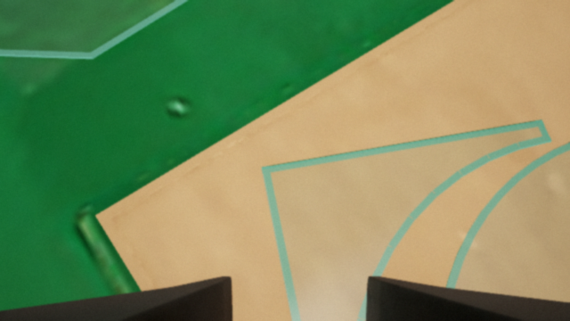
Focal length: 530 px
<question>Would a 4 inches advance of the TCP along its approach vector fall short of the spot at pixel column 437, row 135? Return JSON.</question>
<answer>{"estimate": false}</answer>
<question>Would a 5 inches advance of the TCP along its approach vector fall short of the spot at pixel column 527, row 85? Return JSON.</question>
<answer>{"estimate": false}</answer>
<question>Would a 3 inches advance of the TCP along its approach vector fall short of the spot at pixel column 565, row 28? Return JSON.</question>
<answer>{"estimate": true}</answer>
